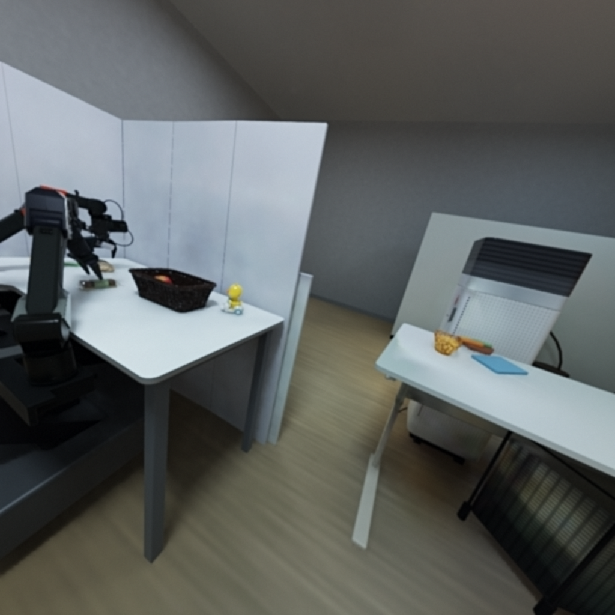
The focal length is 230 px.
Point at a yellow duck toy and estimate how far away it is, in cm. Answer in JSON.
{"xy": [236, 293], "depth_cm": 92.1}
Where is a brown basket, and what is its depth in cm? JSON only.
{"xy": [176, 297], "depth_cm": 81.6}
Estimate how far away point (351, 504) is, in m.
1.046
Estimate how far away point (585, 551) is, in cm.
74.0
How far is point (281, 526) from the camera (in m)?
0.915
